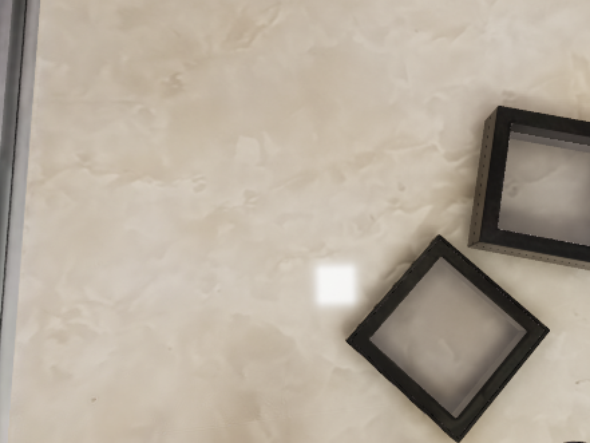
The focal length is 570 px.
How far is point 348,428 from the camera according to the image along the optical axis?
0.898 feet

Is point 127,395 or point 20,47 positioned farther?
point 20,47

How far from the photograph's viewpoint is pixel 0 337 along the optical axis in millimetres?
351

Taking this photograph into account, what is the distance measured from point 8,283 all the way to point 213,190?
15.7cm

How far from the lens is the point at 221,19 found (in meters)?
0.31

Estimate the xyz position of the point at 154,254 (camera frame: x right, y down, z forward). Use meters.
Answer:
(-0.072, 0.017, 0.291)

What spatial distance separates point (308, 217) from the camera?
0.29m

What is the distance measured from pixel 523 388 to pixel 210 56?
9.28 inches

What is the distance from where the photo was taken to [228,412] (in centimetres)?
27.6

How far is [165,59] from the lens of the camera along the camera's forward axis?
12.19 inches

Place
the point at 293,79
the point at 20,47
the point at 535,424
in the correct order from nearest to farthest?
1. the point at 535,424
2. the point at 293,79
3. the point at 20,47

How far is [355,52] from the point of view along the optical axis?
0.31 meters

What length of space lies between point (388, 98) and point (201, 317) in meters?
0.15

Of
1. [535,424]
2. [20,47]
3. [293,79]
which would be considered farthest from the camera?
[20,47]

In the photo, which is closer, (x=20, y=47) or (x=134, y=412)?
(x=134, y=412)

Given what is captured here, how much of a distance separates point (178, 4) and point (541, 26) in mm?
201

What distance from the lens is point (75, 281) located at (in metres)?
0.29

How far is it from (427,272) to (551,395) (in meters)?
0.09

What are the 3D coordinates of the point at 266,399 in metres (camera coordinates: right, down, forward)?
(-0.014, 0.087, 0.277)

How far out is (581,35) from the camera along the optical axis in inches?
12.10

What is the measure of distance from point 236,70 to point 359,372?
6.74 inches

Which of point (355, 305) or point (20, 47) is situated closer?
point (355, 305)

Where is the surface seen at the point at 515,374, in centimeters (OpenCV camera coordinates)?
(10.9, 7.5, 27.7)
